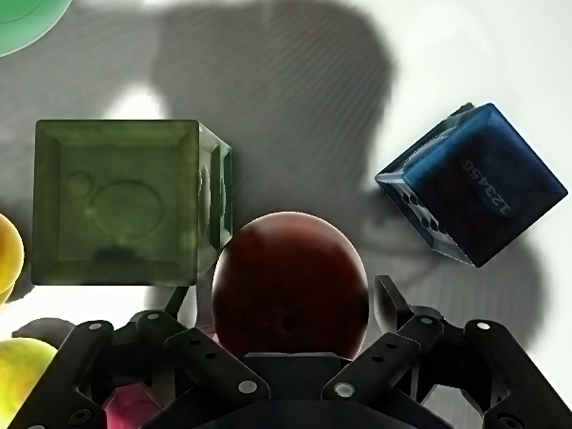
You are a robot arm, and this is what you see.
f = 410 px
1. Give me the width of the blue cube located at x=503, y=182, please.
7.5 cm, roughly.
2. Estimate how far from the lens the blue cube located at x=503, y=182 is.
Somewhere near 18.5 cm.
